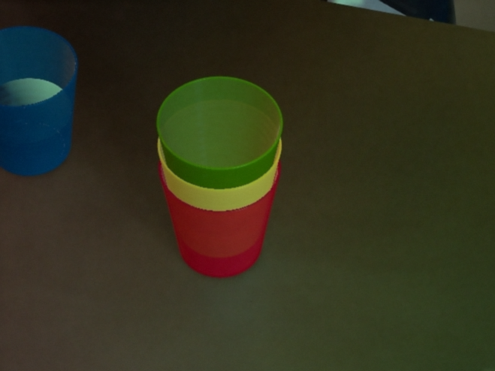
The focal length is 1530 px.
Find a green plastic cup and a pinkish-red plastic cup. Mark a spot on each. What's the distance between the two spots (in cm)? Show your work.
Green plastic cup: at (225, 111), depth ~ 98.2 cm
Pinkish-red plastic cup: at (241, 230), depth ~ 97.3 cm
Difference across the image ~ 7.7 cm
Depth difference = 98.2 - 97.3 = 0.9 cm
Straight-line distance = sqrt(difference across the image**2 + depth difference**2) = sqrt(7.7**2 + 0.9**2) = 7.8 cm
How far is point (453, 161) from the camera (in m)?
1.094
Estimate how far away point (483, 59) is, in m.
1.162
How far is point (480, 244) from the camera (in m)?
1.045
